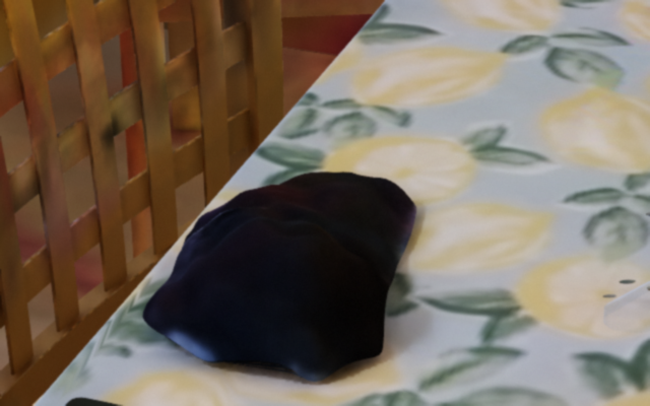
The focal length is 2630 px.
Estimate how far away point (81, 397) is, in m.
1.088
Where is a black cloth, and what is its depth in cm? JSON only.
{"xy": [269, 249], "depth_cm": 115.0}
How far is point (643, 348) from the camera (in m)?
1.162
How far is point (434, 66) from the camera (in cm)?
141.7
